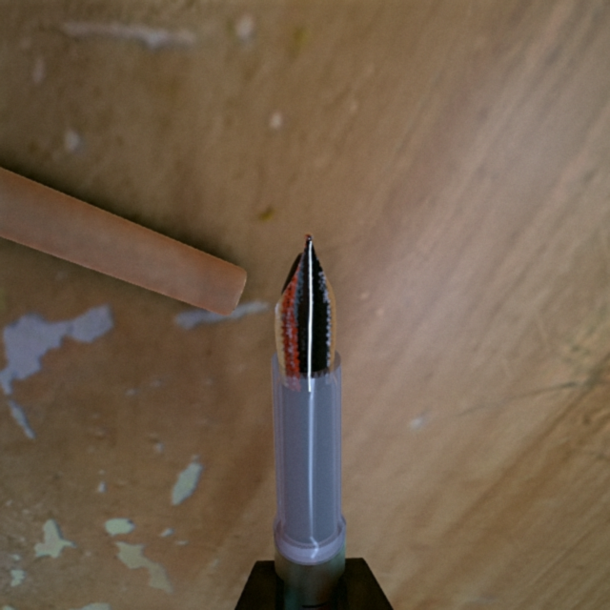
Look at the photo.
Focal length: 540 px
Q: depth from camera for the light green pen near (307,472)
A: Its depth is about 2.9 inches.
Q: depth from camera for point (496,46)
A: Its depth is about 3.4 inches.
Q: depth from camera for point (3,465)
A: Its depth is about 4.9 inches.
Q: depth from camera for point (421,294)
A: Its depth is about 4.2 inches.
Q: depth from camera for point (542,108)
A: Its depth is about 3.6 inches.
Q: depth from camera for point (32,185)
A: Its depth is about 3.5 inches.
